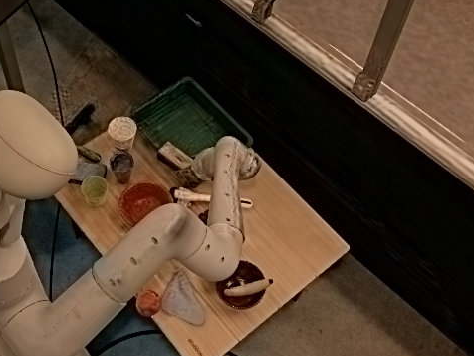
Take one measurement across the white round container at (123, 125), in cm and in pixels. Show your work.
True size: about 8.2 cm
Edge pixels: (109, 134), (135, 134)
Size in pixels = 135 - 109 = 26 px
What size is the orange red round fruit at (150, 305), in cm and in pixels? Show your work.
True size: about 7.3 cm
Edge pixels: (139, 294), (158, 313)
Size in pixels = sqrt((158 - 139)^2 + (313 - 294)^2) = 27 px
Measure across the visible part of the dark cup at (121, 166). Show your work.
True size: about 10.5 cm
Edge pixels: (121, 151), (121, 184)
Size in pixels = 184 - 151 = 33 px
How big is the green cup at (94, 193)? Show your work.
True size: about 10.1 cm
Edge pixels: (94, 175), (94, 208)
Size in pixels = 208 - 175 = 33 px
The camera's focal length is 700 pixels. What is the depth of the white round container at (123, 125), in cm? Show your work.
Depth = focal length * true size / size in pixels = 700 * 8.2 / 26 = 220.8 cm
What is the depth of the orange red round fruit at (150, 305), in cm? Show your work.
Depth = focal length * true size / size in pixels = 700 * 7.3 / 27 = 189.3 cm
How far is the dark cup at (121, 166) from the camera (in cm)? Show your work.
Depth = focal length * true size / size in pixels = 700 * 10.5 / 33 = 222.7 cm
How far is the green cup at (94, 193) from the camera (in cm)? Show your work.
Depth = focal length * true size / size in pixels = 700 * 10.1 / 33 = 214.2 cm
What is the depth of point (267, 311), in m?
2.00
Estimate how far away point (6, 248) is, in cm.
146.9
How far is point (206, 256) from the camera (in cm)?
152.4
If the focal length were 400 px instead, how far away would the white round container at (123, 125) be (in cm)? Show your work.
Depth = focal length * true size / size in pixels = 400 * 8.2 / 26 = 126.2 cm
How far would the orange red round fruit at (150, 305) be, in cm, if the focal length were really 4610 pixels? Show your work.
Depth = focal length * true size / size in pixels = 4610 * 7.3 / 27 = 1246.4 cm
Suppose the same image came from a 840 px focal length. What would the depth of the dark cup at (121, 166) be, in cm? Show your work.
Depth = focal length * true size / size in pixels = 840 * 10.5 / 33 = 267.3 cm
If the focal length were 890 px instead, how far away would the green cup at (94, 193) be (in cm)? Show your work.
Depth = focal length * true size / size in pixels = 890 * 10.1 / 33 = 272.4 cm
